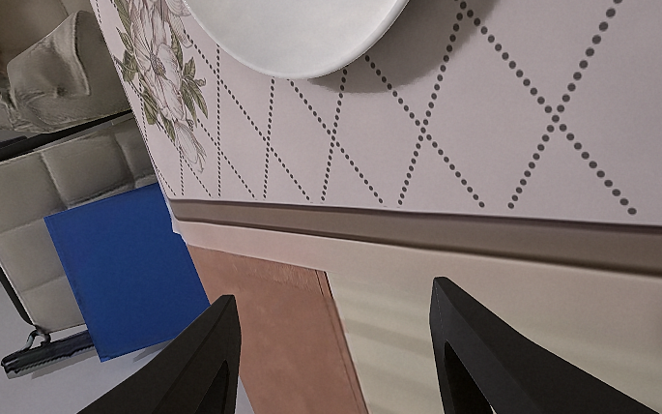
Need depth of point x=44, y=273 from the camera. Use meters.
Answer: Approx. 0.971 meters.
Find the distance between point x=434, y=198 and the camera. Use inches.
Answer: Approx. 10.4 inches.
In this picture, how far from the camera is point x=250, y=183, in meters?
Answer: Approx. 0.388 meters.
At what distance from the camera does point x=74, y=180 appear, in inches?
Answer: Approx. 38.4 inches.
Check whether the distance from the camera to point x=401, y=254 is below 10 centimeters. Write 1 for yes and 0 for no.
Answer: 0
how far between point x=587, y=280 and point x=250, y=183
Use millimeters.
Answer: Approx. 255 millimeters.
